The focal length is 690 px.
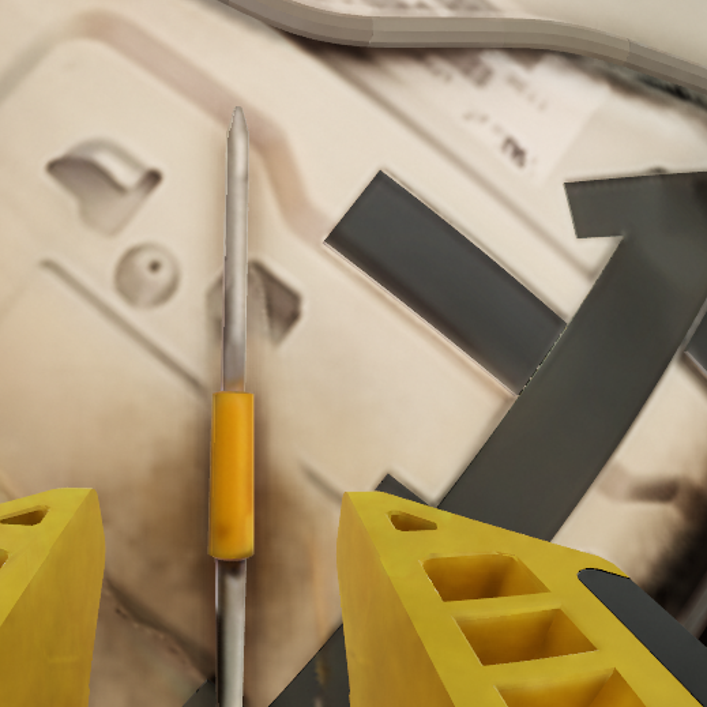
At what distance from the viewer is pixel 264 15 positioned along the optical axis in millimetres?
153

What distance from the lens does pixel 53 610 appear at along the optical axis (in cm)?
6.7

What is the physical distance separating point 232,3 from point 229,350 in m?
0.086

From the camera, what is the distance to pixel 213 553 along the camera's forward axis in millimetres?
142

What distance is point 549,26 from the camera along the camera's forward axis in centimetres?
16.2

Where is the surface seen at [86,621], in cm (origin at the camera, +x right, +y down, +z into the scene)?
(-3.4, 3.6, 8.2)

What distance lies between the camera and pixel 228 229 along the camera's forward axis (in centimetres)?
14.9

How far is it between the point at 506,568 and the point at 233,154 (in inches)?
4.38

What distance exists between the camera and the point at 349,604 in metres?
0.089

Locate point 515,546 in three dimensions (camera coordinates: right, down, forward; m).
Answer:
(0.019, 0.022, 0.075)

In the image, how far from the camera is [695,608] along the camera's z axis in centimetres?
16.4

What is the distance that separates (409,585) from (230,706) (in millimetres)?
98

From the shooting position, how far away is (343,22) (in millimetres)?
155

